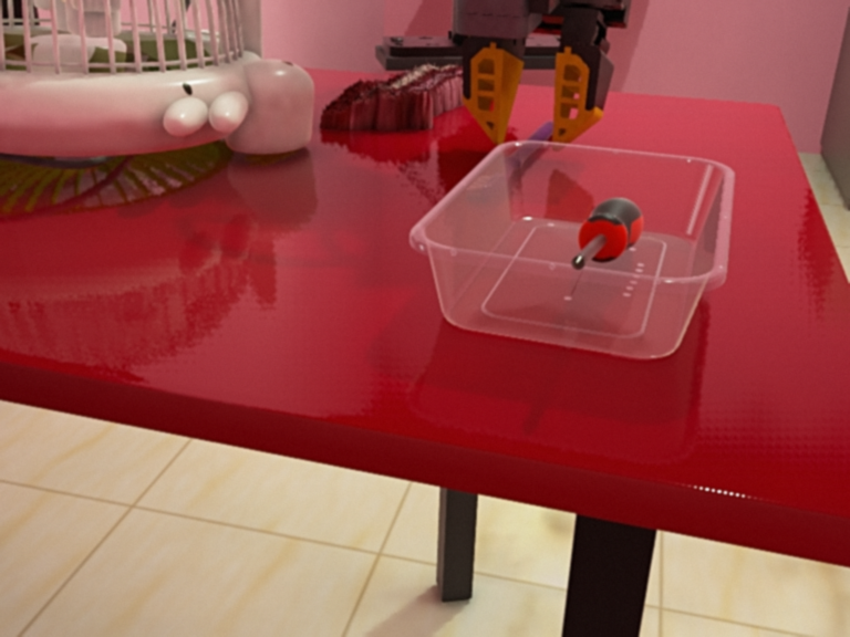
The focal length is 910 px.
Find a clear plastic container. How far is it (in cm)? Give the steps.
Position in the image: (500, 264)
Endpoints: (410, 230), (727, 264)
Size in the image = sqrt((727 - 410)^2 + (264 - 230)^2) = 319 px
Physical size ≈ 11.8 cm
Depth = focal length * physical size / size in the image = 910 * 11.8 / 319 = 33.7 cm
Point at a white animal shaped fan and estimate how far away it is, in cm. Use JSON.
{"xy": [114, 84], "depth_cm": 48.4}
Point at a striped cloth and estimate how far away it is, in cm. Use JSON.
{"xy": [436, 85], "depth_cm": 69.8}
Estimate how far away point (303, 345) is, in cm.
34.6
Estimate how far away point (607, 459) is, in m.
0.28
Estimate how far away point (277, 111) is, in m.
0.56
